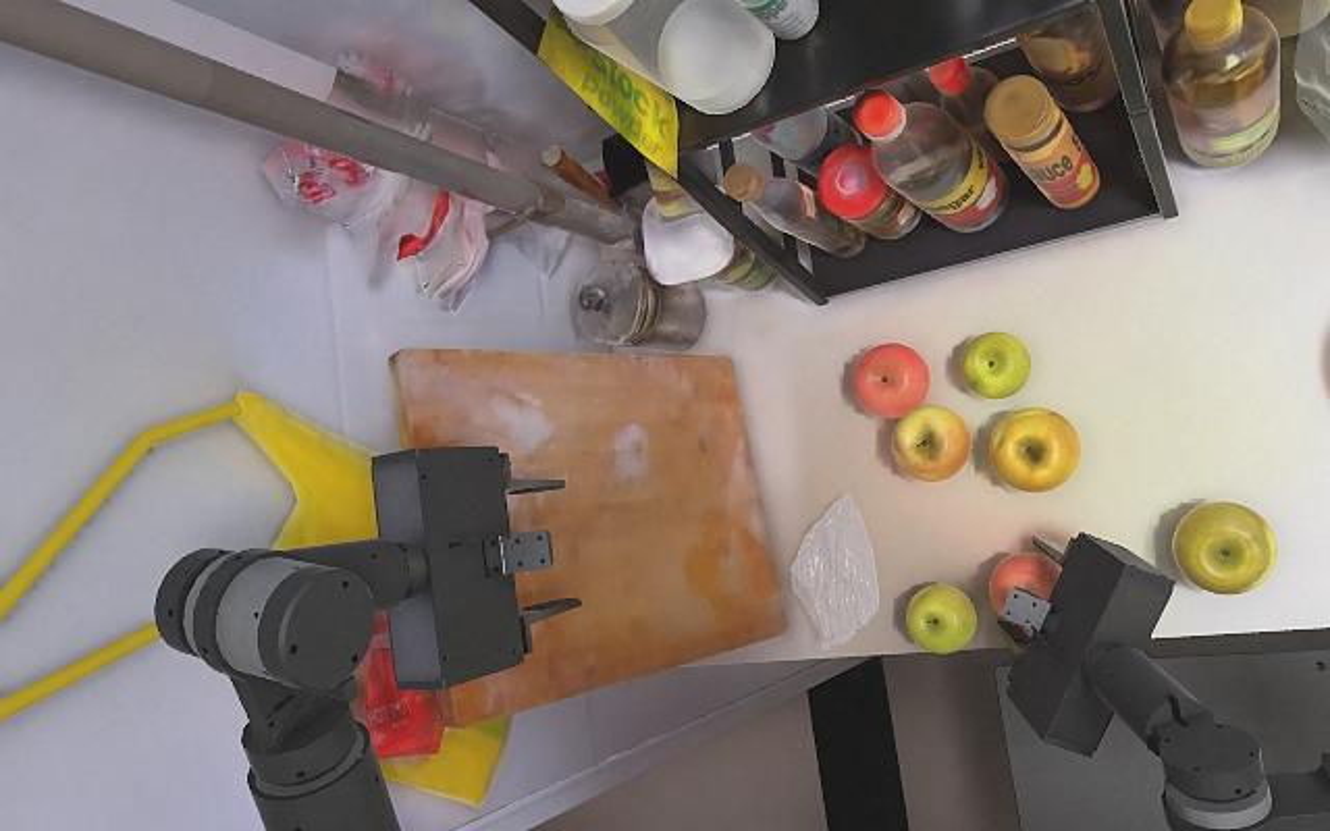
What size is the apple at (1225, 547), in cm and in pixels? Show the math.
Actual size: about 7.7 cm
Opposite edges: (1225, 501), (1225, 593)
Size in the image = 593 - 501 = 92 px
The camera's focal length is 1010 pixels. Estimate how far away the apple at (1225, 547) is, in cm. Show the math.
Depth = focal length * actual size / size in the image = 1010 * 7.7 / 92 = 84.5 cm
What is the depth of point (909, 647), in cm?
103.4
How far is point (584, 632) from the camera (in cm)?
89.2
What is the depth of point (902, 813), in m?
1.816
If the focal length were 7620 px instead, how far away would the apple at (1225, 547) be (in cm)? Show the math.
Depth = focal length * actual size / size in the image = 7620 * 7.7 / 92 = 637.8 cm
